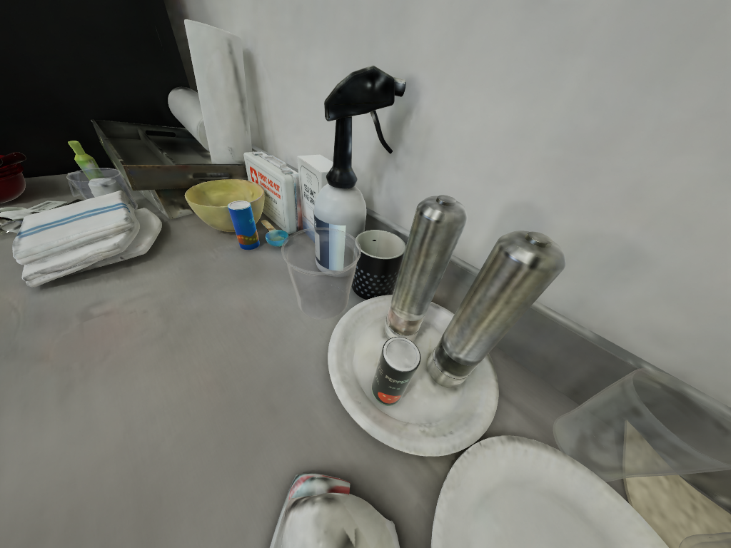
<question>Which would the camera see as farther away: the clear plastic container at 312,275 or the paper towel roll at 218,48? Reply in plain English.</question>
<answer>I'd go with the paper towel roll.</answer>
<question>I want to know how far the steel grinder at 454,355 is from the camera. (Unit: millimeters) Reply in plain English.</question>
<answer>That's 259 mm.</answer>
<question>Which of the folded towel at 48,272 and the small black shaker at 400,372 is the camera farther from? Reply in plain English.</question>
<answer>That would be the folded towel.</answer>
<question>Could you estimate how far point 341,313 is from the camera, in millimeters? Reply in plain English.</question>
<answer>I'd estimate 379 mm.</answer>
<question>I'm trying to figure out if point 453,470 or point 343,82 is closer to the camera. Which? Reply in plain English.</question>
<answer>Point 453,470 is closer to the camera.</answer>
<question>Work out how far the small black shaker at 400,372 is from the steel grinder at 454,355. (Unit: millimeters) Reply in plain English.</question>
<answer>It's about 80 mm.</answer>
